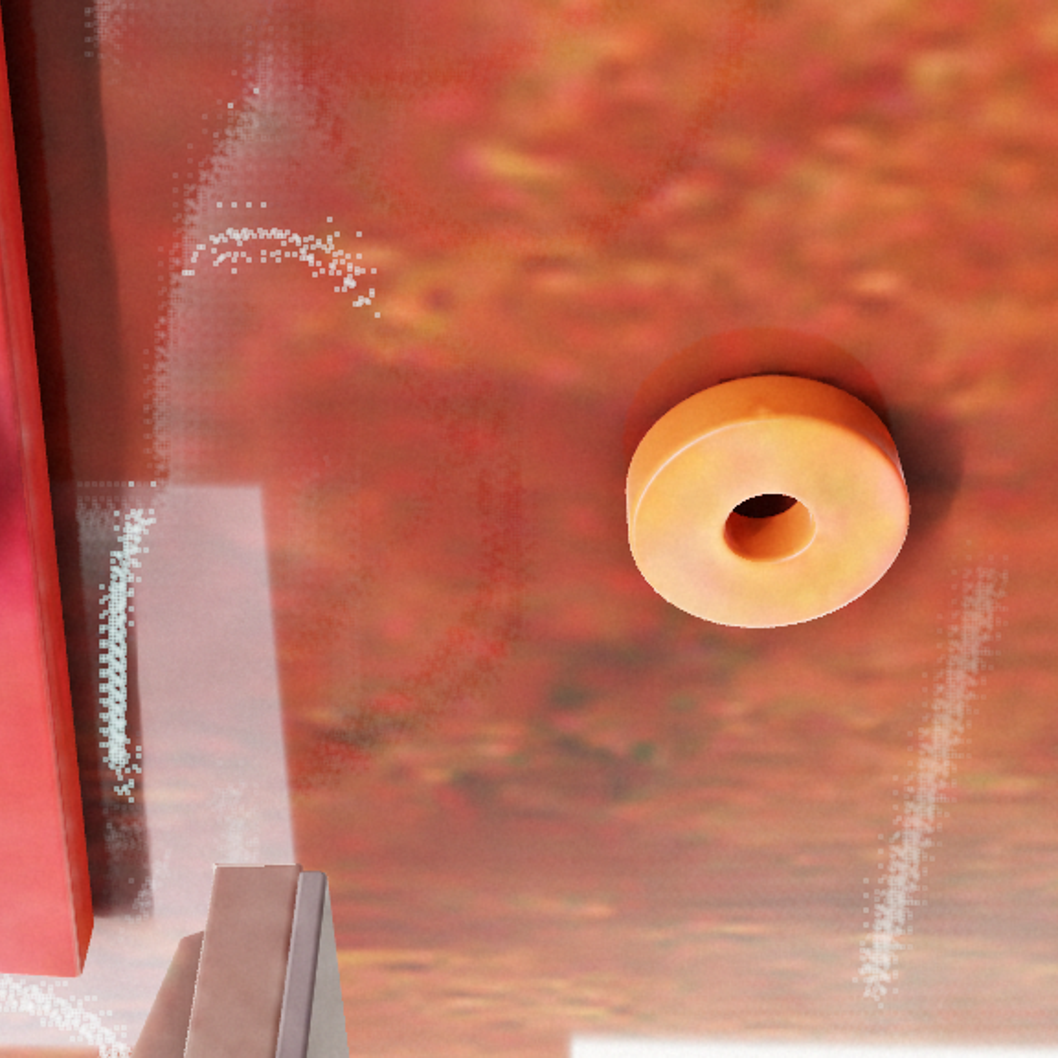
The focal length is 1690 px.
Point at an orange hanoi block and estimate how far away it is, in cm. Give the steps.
Position in the image: (719, 568)
Edges: (628, 513), (907, 488)
Span in the image = √((907 - 628)² + (513 - 488)²) = 280 px
True span ≈ 3.0 cm
Distance = focal length × true span / span in the image = 1690 × 3.0 / 280 = 18.1 cm
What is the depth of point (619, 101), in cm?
15.9
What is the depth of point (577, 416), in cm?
18.4
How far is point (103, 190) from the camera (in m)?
0.166
